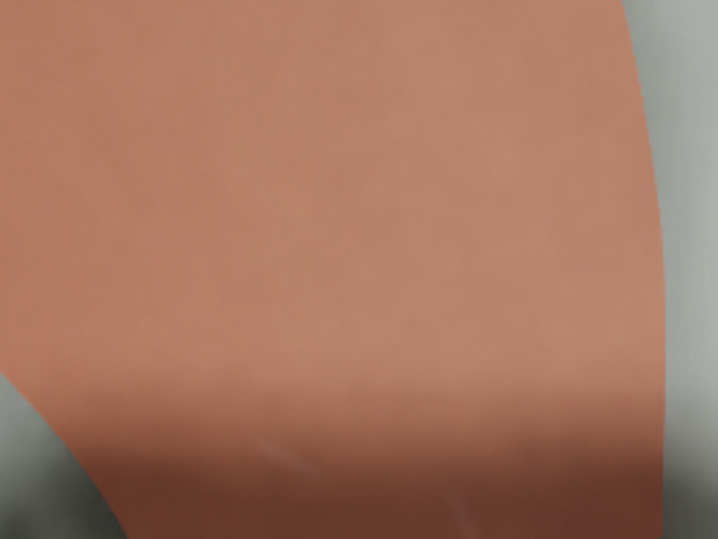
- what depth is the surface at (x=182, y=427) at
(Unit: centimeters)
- 9.1 centimeters
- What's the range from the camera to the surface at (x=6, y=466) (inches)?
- 3.7 inches
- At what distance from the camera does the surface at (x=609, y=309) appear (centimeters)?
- 8.8 centimeters
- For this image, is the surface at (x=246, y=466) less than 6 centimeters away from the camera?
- Nope
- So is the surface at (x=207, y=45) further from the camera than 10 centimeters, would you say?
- Nope
